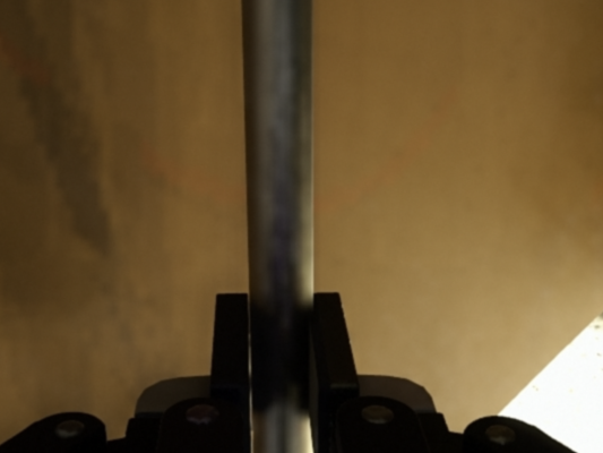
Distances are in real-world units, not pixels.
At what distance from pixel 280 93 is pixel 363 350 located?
0.417 ft

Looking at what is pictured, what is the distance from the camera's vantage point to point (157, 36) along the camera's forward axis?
0.529 ft

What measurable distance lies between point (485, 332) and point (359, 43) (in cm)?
15.0

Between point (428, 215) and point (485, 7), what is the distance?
7.0cm

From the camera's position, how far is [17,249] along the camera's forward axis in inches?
5.65

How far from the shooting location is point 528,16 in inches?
11.96

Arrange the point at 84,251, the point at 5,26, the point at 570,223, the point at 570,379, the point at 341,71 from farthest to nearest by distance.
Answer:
the point at 570,379, the point at 570,223, the point at 341,71, the point at 84,251, the point at 5,26

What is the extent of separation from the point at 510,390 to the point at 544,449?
252 mm

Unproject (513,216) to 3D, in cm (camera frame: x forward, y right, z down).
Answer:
(32.7, 8.1, -0.4)

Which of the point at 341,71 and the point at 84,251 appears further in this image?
the point at 341,71

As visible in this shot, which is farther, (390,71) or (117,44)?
(390,71)

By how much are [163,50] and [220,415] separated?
7.4cm

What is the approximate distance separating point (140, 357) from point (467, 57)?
0.501ft

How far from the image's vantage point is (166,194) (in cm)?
17.1

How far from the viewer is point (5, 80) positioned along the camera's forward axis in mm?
136

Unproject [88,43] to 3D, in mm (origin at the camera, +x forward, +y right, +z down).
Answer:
(148, -38, -32)

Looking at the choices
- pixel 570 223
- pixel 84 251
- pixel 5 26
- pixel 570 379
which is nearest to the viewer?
pixel 5 26

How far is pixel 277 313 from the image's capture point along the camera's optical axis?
6.02 inches

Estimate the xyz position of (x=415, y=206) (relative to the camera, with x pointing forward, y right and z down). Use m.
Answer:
(0.261, 0.035, -0.006)

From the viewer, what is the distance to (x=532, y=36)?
31.0 centimetres

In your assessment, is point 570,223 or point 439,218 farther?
point 570,223

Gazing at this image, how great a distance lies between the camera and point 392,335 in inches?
10.39

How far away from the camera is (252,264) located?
0.501ft
